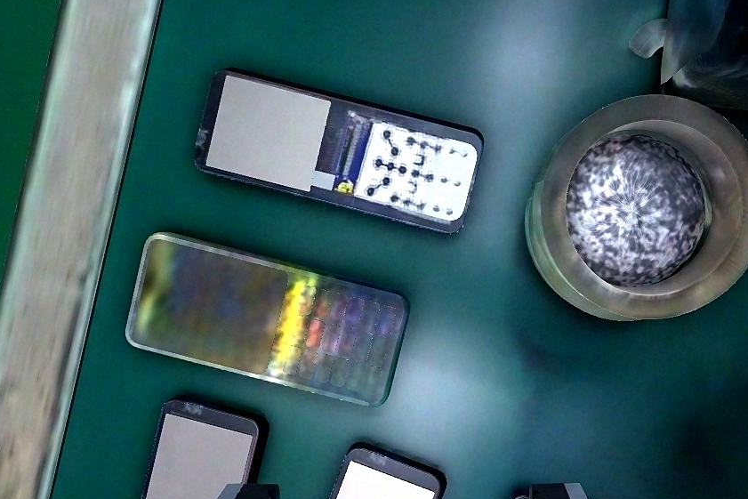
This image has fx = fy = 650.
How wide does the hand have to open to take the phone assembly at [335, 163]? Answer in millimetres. 51mm.
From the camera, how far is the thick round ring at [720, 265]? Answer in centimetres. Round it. 26cm.
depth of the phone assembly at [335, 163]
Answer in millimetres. 300mm.
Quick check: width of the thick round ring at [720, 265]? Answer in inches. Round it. 4in.
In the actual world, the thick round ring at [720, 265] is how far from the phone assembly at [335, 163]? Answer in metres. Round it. 0.17m.
